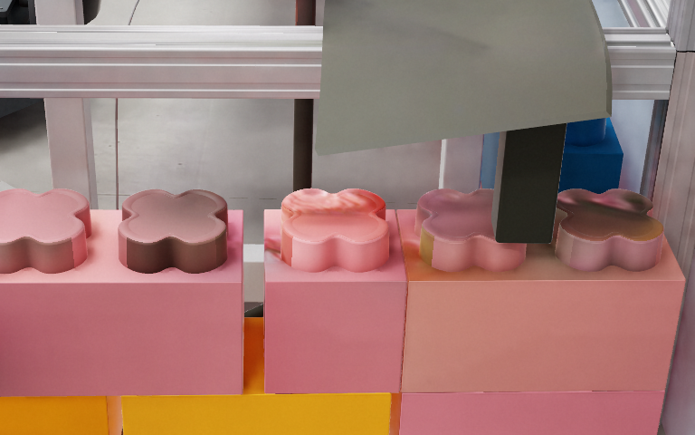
Give the depth of the block at (618,294) relative to the camera.

I'd estimate 1.5 m.

Tell me how far into the scene the spot at pixel (38,83) sits, measured from the camera.

Approximately 1.5 m.

Depth to the spot at pixel (671,62), please.

Looks like 1.5 m.

From this vantage point, how far off is the spot at pixel (87,29)?

It's about 1.5 m away.

please estimate depth for the spot at pixel (125,320)

It's about 1.5 m away.

